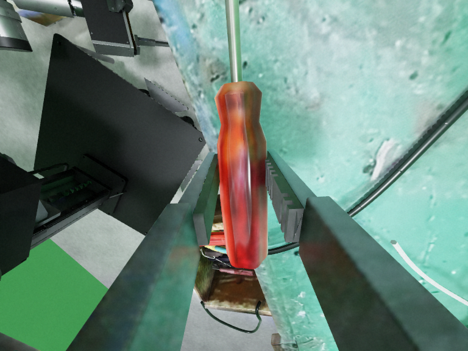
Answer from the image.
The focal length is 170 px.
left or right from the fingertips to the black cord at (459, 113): right
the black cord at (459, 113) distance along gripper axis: 0.023 m
